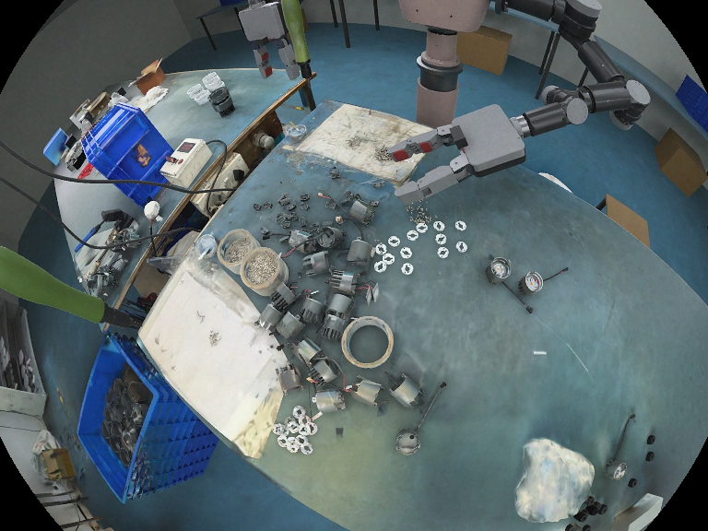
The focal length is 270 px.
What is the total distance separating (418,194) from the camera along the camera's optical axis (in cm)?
49.9

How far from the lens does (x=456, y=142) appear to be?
0.442m

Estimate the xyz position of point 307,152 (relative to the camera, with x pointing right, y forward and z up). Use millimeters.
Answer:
(-133, 721, 323)

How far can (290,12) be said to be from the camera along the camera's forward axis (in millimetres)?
411

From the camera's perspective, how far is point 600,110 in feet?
1.097

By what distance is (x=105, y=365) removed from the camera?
2.644 ft

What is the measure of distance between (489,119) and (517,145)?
3.62 inches

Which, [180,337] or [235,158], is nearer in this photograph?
[180,337]

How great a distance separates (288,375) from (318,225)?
33.7 centimetres

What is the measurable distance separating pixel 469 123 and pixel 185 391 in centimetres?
84.8

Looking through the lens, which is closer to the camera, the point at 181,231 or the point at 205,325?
the point at 205,325

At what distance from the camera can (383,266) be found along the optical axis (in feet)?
1.851

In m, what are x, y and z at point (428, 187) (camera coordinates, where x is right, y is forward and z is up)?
(0.144, 0.497, 0.151)

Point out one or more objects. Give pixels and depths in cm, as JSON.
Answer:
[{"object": "white board", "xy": [177, 335], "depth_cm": 54.9}, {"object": "off-white board", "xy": [347, 121], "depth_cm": 75.9}, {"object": "blue crate", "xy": [128, 450], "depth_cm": 69.0}]

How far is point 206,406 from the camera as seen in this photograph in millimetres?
478

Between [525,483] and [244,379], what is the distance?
62.8 centimetres

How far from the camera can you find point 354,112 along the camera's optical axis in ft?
2.545

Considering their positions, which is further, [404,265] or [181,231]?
[181,231]
